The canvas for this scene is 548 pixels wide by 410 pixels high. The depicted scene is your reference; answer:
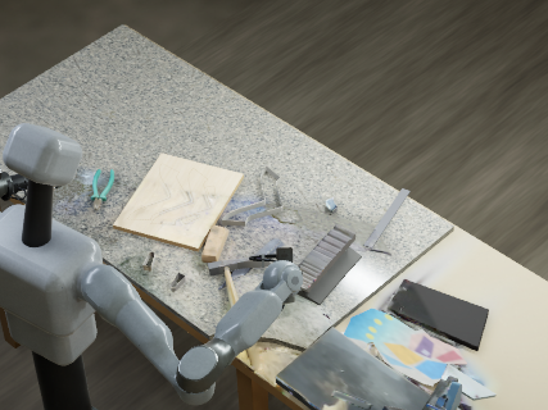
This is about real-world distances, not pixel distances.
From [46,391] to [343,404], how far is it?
82.3 cm

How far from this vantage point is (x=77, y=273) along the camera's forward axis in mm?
3830

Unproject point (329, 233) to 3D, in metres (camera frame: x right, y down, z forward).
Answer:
(0.153, 0.080, 4.336)

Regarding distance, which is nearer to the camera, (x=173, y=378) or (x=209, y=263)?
(x=173, y=378)

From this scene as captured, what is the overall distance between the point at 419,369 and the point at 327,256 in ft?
1.354

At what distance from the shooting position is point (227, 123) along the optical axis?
4802mm

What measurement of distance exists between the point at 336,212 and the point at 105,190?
26.81 inches

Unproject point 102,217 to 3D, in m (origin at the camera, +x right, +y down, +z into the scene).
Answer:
(-0.498, 0.035, 4.522)

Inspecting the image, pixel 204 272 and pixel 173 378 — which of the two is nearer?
pixel 173 378

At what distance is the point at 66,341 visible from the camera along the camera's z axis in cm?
400.5

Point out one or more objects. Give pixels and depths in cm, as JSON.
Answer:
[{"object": "light wooden board", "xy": [171, 192], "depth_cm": 456.3}, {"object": "black rectangular slab", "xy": [435, 311], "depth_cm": 421.8}, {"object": "ribbed block", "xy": [315, 287], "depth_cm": 427.4}, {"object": "long grey metal strip", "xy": [402, 194], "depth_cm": 454.5}, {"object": "brown block", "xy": [212, 249], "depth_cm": 437.1}]

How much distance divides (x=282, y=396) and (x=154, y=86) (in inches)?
51.44

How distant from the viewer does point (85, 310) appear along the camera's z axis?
3928 millimetres

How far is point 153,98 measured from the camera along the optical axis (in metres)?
4.902

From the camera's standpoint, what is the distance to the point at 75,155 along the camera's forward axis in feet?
12.138

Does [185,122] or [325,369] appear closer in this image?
[325,369]

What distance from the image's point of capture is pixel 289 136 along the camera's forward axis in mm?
4750

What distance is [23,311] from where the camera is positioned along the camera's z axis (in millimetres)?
3937
